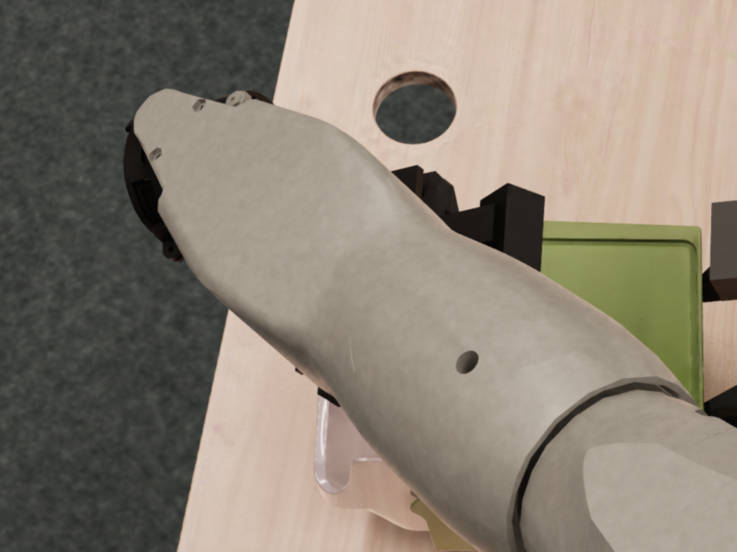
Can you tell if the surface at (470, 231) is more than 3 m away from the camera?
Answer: No
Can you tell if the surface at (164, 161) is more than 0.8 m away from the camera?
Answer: Yes
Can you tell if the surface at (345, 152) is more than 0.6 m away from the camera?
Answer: Yes
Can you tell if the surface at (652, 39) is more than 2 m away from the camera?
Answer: No
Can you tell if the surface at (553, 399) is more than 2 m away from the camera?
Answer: No
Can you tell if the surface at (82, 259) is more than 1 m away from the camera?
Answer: Yes
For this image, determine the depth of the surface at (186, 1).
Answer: The surface at (186, 1) sits 2.44 m from the camera.
